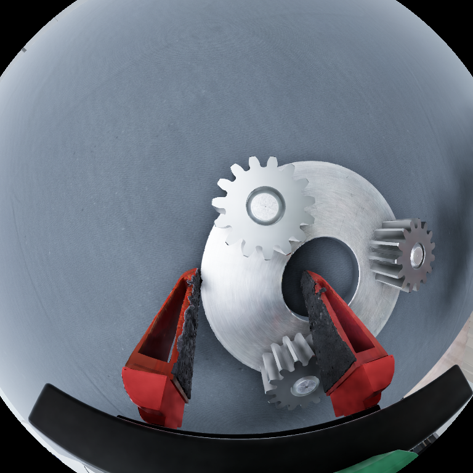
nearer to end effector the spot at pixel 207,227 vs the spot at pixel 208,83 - The spot at pixel 207,227
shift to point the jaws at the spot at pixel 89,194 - 4.3 inches left, 1.8 inches up
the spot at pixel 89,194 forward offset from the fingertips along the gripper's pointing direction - 1.0 inches
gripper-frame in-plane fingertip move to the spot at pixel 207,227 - 1.0 inches left, 0.9 inches up
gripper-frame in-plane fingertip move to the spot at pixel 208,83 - 1.1 inches left, 4.5 inches up
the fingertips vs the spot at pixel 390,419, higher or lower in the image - Higher
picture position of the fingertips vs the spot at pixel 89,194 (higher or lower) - Lower
